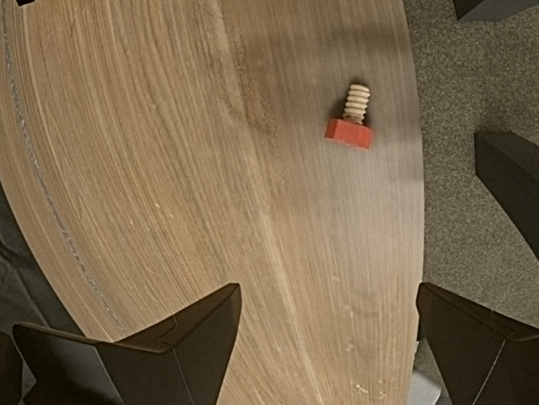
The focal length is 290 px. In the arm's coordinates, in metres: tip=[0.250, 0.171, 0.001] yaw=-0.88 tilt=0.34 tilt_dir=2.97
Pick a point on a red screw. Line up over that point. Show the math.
Red screw: at (359, 94)
Where the gripper would land: (358, 197)
Offset right in the picture ≈ -0.003 m
Offset up in the picture ≈ 0.070 m
Picture right, in the arm's axes = (cos(yaw), sin(yaw)) = (cos(-0.88), sin(-0.88)) = (0.637, -0.771)
Picture up, in the arm's axes = (-sin(yaw), cos(yaw)) = (0.771, 0.637)
Move = offset right · picture right + offset up · picture up = -0.003 · (0.637, -0.771) + 0.070 · (0.771, 0.637) = (0.052, 0.047) m
Target = tip + move = (0.250, 0.171) + (0.052, 0.047) = (0.302, 0.218) m
Length of the move = √(0.052² + 0.047²) = 0.070 m
Lined up to begin with (within 0.02 m)? 0.070 ≥ 0.02, so no
